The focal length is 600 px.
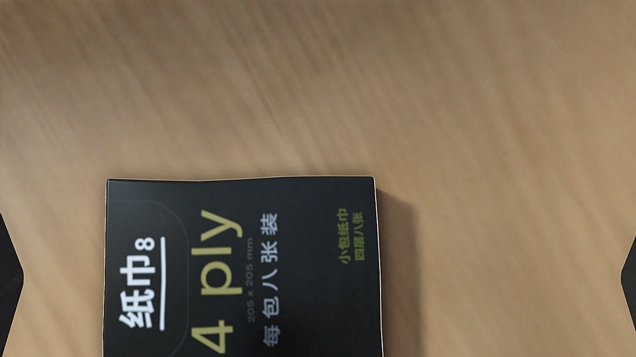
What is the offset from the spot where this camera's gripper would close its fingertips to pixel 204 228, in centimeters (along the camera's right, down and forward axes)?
(-2.7, 0.2, 4.8)

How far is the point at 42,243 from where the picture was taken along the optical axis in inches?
6.19

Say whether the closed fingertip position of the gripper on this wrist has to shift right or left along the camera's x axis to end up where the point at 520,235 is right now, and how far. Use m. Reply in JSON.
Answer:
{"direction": "right", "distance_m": 0.053}

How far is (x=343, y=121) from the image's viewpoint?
0.161 metres

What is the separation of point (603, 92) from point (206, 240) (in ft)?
0.370

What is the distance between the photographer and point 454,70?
6.42 inches

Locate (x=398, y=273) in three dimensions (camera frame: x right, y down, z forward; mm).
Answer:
(21, 25, 156)

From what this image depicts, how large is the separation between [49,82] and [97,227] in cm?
4.2

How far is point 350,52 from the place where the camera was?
0.537 feet

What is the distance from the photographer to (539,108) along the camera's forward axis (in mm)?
162

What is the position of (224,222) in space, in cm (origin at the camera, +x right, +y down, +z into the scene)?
(-2.1, 1.0, 13.7)

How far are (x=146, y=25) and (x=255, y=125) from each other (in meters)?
0.041

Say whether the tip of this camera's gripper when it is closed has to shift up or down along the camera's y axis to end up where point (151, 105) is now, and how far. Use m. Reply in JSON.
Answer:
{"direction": "up", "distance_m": 0.029}

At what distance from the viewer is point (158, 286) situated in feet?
0.441

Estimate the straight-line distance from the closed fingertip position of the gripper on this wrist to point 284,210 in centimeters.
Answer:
5.0

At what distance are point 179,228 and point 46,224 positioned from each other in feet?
0.150

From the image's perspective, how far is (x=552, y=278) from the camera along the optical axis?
156mm

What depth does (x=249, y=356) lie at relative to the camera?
0.133 m

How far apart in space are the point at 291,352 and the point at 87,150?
0.255 ft

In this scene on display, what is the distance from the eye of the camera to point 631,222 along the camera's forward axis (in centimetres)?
15.8

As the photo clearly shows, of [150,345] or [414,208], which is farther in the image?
[414,208]

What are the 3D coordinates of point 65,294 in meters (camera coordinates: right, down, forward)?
(-0.066, 0.030, 0.156)

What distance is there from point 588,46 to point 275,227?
10.0 cm

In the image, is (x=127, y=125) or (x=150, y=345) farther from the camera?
(x=127, y=125)

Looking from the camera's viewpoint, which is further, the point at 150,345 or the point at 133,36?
the point at 133,36
